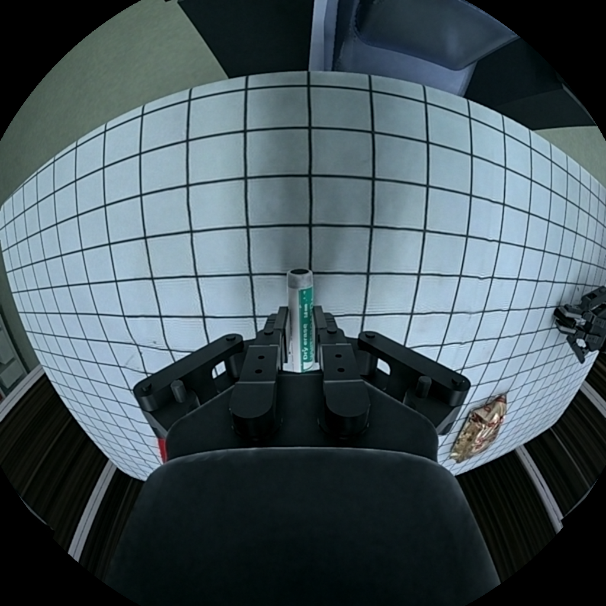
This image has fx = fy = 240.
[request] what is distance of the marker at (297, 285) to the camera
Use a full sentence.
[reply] In camera coordinates, the marker at (297, 285) has a depth of 137 mm.
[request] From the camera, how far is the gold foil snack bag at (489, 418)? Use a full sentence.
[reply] The distance between the lens and the gold foil snack bag at (489, 418) is 257 mm.
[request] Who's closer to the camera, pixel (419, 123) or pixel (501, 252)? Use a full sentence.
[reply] Between pixel (501, 252) and pixel (419, 123), the nearer to the camera turns out to be pixel (419, 123).
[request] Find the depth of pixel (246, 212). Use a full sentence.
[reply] The camera is separated from pixel (246, 212) by 168 mm.
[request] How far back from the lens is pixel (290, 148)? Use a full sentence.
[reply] The range from the camera to pixel (290, 148) is 149 mm.
